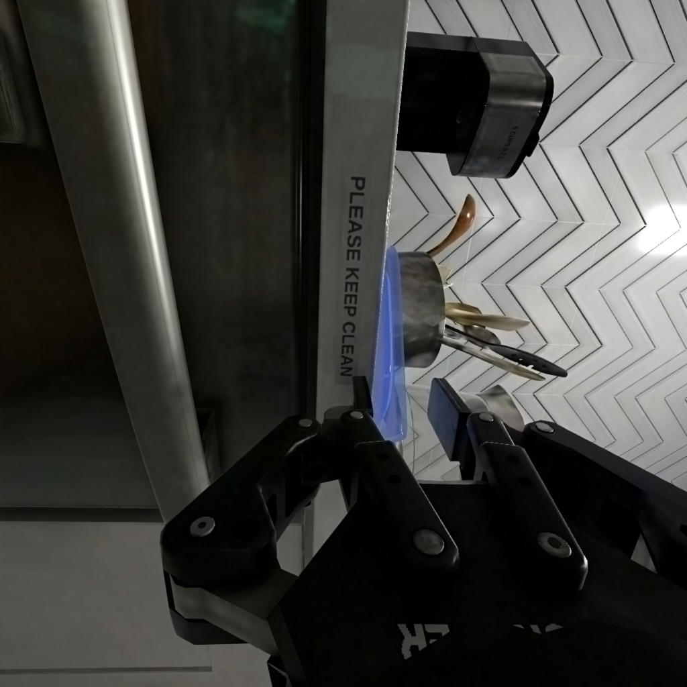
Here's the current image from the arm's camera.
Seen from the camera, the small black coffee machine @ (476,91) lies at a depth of 0.467 m.
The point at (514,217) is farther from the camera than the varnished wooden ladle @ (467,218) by 0.176 m.
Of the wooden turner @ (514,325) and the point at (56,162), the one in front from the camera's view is the point at (56,162).
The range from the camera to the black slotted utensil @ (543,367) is 0.556 m.
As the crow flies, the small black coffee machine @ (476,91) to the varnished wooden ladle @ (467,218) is 0.180 m.
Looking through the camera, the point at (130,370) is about 0.148 m away.
